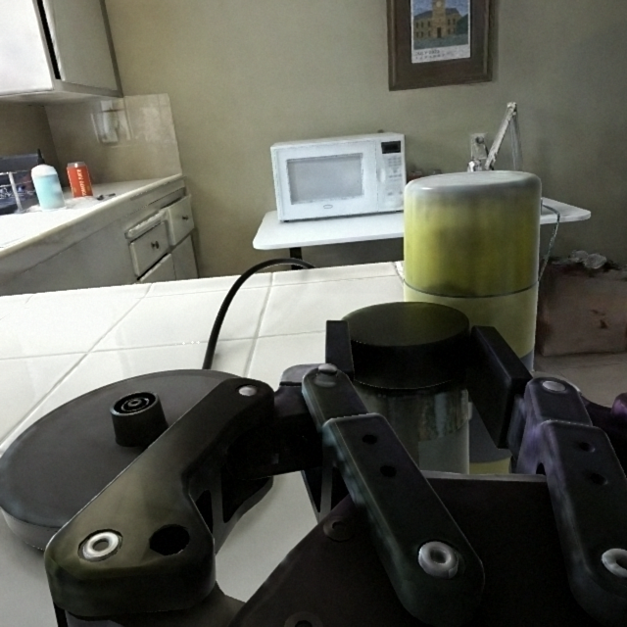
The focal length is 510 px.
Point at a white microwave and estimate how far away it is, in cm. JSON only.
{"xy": [299, 171], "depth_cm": 205.5}
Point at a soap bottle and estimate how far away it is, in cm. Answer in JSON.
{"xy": [52, 200], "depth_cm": 153.1}
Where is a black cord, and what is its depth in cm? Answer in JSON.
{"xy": [263, 265], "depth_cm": 54.7}
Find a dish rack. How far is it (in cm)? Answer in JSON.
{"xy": [6, 210], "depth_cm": 154.5}
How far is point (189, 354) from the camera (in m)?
0.441
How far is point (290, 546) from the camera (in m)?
0.229
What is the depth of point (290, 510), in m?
0.250
